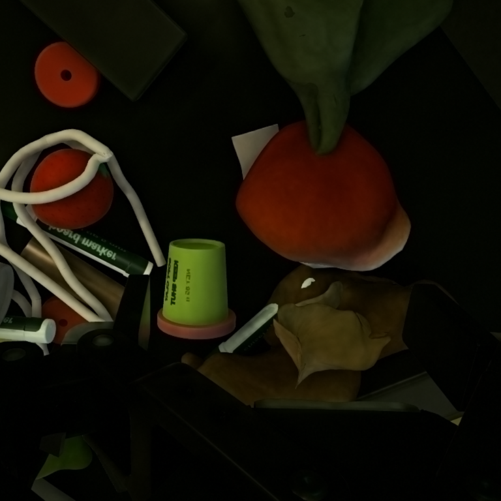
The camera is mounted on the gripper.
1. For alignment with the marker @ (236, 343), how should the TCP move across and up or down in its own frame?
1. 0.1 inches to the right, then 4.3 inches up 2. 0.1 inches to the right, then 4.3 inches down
2
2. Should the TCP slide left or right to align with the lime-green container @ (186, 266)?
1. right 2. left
2
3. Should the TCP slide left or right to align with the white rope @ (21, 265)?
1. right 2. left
2
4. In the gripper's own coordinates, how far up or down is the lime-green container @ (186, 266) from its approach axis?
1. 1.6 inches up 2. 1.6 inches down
2
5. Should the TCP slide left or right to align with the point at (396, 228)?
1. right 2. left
1
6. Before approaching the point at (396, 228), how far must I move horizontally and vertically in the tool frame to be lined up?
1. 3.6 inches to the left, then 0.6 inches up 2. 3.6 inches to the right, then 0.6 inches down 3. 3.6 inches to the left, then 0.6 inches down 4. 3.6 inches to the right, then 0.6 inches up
2
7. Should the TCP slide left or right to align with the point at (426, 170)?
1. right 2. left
1
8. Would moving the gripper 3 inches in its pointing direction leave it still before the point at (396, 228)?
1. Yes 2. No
1
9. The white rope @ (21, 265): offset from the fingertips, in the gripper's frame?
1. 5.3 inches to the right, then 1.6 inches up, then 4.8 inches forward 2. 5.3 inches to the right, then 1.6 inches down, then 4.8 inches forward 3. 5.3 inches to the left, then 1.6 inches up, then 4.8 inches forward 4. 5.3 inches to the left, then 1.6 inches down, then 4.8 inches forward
4
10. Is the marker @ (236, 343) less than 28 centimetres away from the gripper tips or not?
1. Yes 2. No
1
